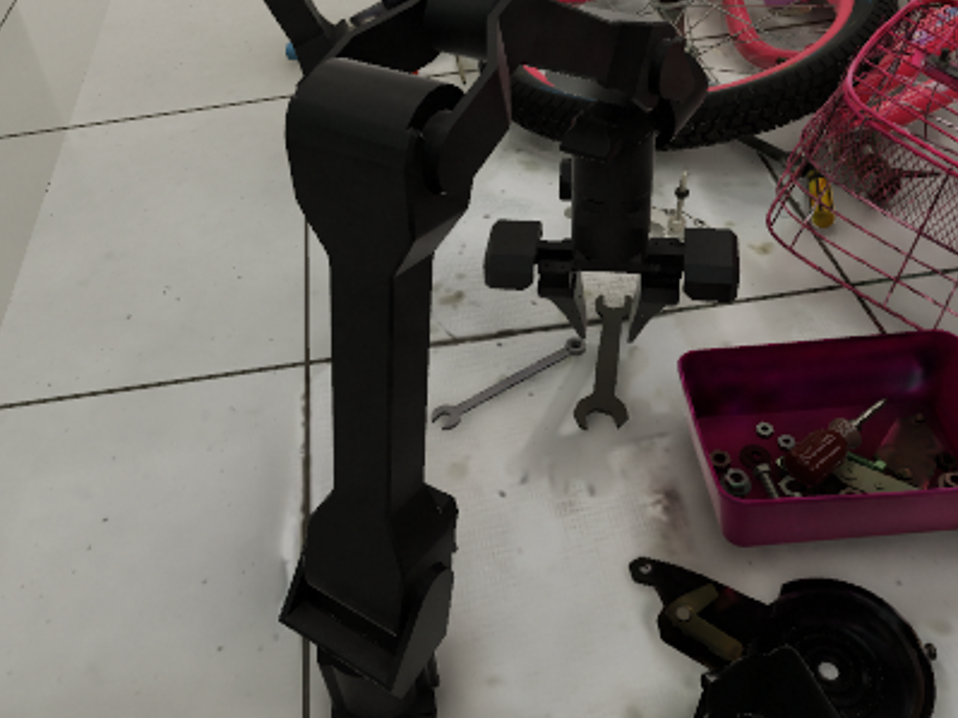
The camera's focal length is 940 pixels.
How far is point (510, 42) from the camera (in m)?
0.437
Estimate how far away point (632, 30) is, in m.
0.556
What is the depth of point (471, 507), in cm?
70.3
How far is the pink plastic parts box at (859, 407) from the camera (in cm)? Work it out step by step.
Physical size ≈ 14.9 cm
Edges: (853, 336), (871, 537)
Size in the image = √((871 − 853)² + (537 − 336)²) = 202 px
Depth = focal length × physical size ÷ size in the image = 940 × 14.9 ÷ 202 = 69.3 cm
